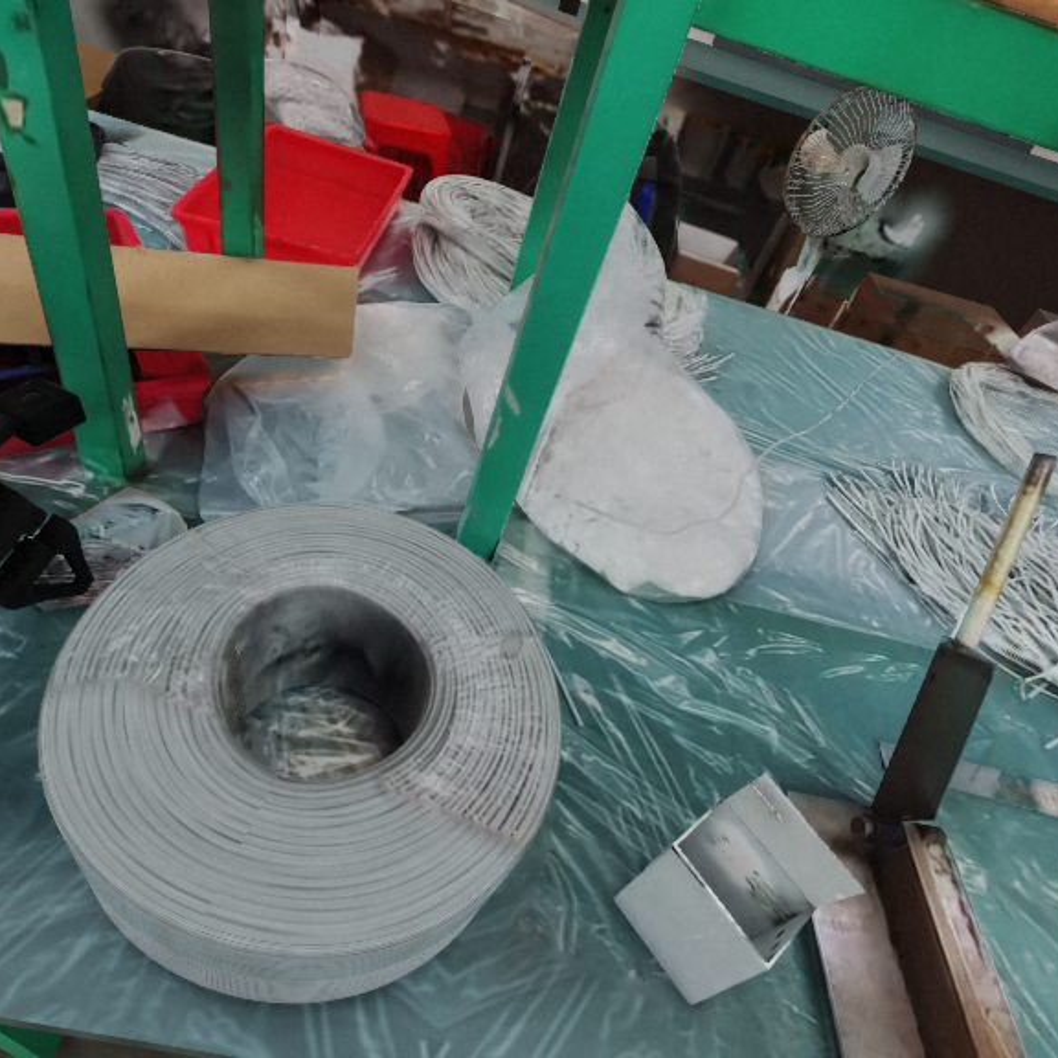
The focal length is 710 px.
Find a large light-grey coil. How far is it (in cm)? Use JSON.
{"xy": [120, 799], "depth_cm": 36.8}
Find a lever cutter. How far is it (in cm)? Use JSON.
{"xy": [886, 937], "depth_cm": 55.5}
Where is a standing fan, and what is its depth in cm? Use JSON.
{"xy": [838, 168], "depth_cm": 173.0}
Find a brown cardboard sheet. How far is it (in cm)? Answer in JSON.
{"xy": [243, 303], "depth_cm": 75.0}
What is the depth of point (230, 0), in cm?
68.0
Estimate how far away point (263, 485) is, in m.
0.694
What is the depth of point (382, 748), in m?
0.561
